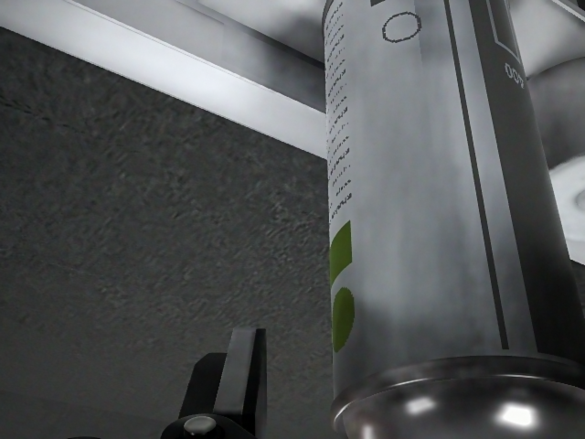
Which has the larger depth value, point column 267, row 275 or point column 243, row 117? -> Point column 267, row 275 is further away.
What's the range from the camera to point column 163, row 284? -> Maybe 1831 millimetres.
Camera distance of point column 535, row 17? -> Maybe 250 millimetres.
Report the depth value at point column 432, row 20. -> 205 millimetres.
